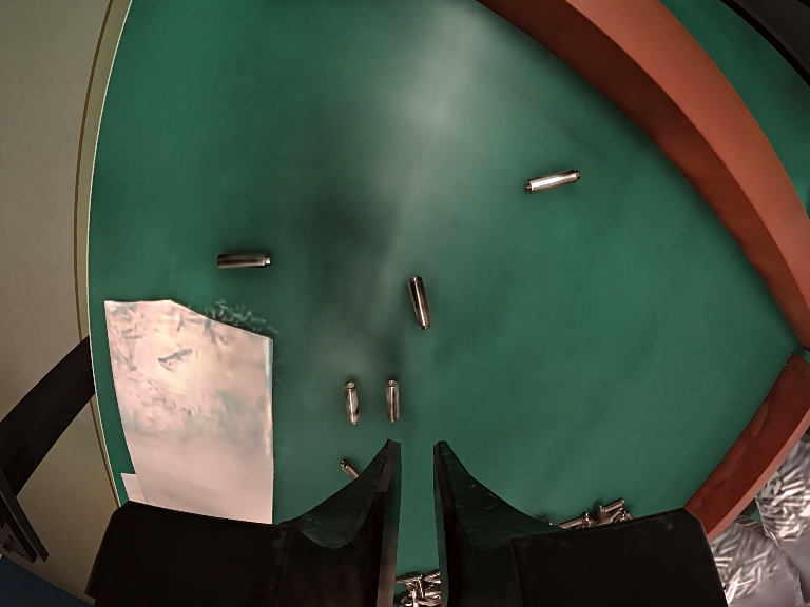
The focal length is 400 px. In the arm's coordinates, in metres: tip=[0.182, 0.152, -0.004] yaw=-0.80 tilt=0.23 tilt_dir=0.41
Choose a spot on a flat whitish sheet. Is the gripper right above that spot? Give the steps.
Flat whitish sheet: at (187, 441)
Where the gripper would land: (407, 377)
Gap right in the picture ≈ -0.115 m
Gap up in the picture ≈ -0.036 m
Picture right, in the arm's axes = (cos(yaw), sin(yaw)) = (cos(-0.80), sin(-0.80)) = (0.697, -0.717)
Picture up, in the arm's axes = (-sin(yaw), cos(yaw)) = (0.717, 0.697)
Move = gap right * picture right + gap up * picture up = -0.115 * (0.697, -0.717) + (-0.036) * (0.717, 0.697) = (-0.106, 0.057) m
Goal = tip + move = (0.182, 0.152) + (-0.106, 0.057) = (0.076, 0.209) m
Distance to move = sqrt((-0.106)^2 + 0.057^2) = 0.120 m
Lined up (within 0.02 m)? 0.120 >= 0.02, so no
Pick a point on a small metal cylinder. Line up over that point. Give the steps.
Small metal cylinder: at (418, 301)
Where the gripper would land: (407, 377)
Gap right in the picture ≈ 0.004 m
Gap up in the picture ≈ 0.038 m
Picture right, in the arm's axes = (cos(yaw), sin(yaw)) = (cos(-0.80), sin(-0.80)) = (0.697, -0.717)
Picture up, in the arm's axes = (-sin(yaw), cos(yaw)) = (0.717, 0.697)
Move = gap right * picture right + gap up * picture up = 0.004 * (0.697, -0.717) + 0.038 * (0.717, 0.697) = (0.030, 0.024) m
Goal = tip + move = (0.182, 0.152) + (0.030, 0.024) = (0.212, 0.176) m
Distance to move = sqrt(0.030^2 + 0.024^2) = 0.038 m
Lined up to begin with (within 0.02 m)? 0.038 >= 0.02, so no
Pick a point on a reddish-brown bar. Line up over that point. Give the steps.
Reddish-brown bar: at (740, 474)
Where the gripper would land: (407, 377)
Gap right in the picture ≈ 0.248 m
Gap up in the picture ≈ -0.110 m
Picture right, in the arm's axes = (cos(yaw), sin(yaw)) = (cos(-0.80), sin(-0.80)) = (0.697, -0.717)
Picture up, in the arm's axes = (-sin(yaw), cos(yaw)) = (0.717, 0.697)
Move = gap right * picture right + gap up * picture up = 0.248 * (0.697, -0.717) + (-0.110) * (0.717, 0.697) = (0.094, -0.254) m
Goal = tip + move = (0.182, 0.152) + (0.094, -0.254) = (0.276, -0.102) m
Distance to move = sqrt(0.094^2 + (-0.254)^2) = 0.271 m
Lined up to begin with (within 0.02 m)? 0.271 >= 0.02, so no
